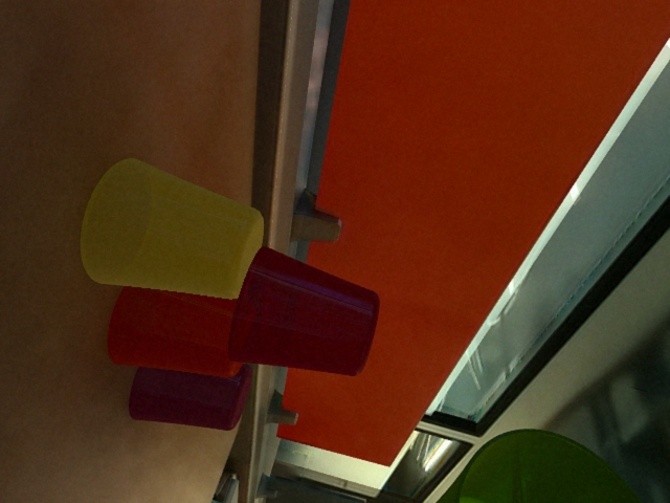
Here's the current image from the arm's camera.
- Determine whether the yellow cup at <197, 236> is located at a distance greater than 4 in from the camera. True or false?
- True
- Determine whether the crimson cup at <285, 288> is located at a distance greater than 7 in from the camera. True or false?
- True
- Determine whether the surface at <324, 74> is located at a distance greater than 60 in from the camera. True or false?
- False
